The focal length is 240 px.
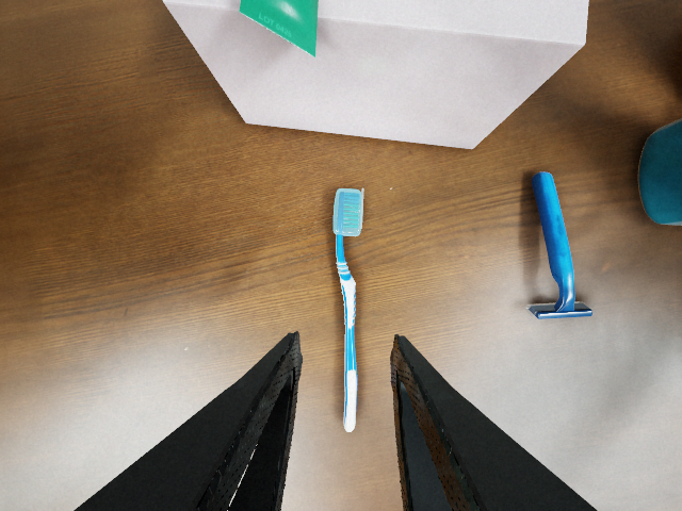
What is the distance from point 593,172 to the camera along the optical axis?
0.635 ft

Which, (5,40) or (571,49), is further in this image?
(5,40)

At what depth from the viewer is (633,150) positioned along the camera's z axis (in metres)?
0.194

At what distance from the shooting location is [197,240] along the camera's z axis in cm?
19.8

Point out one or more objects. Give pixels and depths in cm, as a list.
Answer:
- toothbrush cover (348, 225): 18.0 cm
- blue disposable razor (554, 257): 17.6 cm

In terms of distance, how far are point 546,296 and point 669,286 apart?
96 mm

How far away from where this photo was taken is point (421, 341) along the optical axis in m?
0.190

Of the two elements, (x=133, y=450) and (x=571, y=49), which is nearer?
(x=571, y=49)

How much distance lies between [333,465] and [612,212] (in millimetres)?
300

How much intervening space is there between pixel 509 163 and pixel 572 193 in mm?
55

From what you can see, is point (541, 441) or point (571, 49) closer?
point (571, 49)

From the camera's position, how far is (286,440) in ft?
0.234

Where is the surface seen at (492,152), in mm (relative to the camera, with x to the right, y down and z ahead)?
(125, -85, 196)

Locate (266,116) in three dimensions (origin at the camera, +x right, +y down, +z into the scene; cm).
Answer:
(-5.8, -10.9, 18.6)

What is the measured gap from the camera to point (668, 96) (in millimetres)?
195

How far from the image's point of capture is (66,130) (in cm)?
20.5

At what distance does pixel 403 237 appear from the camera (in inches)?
7.65

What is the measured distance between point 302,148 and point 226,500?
0.207m
